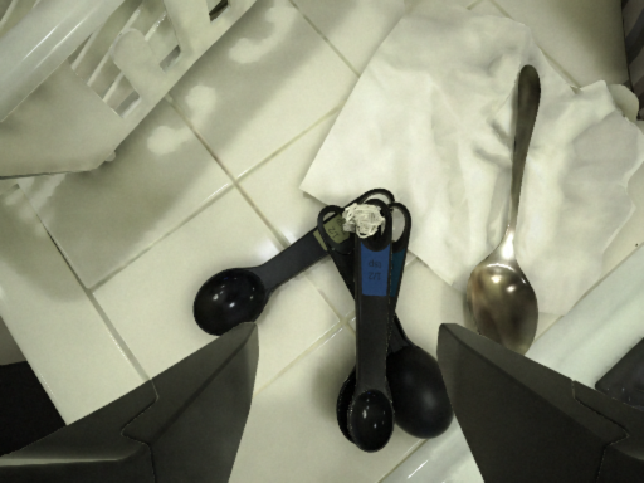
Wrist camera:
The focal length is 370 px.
Checking pixel (x=599, y=429) against the metal spoon @ (x=498, y=305), the farther from the camera turns out to be the metal spoon @ (x=498, y=305).
Checking pixel (x=352, y=210) against the white cloth @ (x=428, y=93), the farther from the camera turns out to be the white cloth @ (x=428, y=93).
Measured point to point, the metal spoon @ (x=498, y=305) and the measuring spoons @ (x=230, y=298) are 15.8 cm apart.
The measuring spoons @ (x=230, y=298) is at a depth of 22.0 cm.
Pixel (x=283, y=69) is at a depth of 25.0 cm.
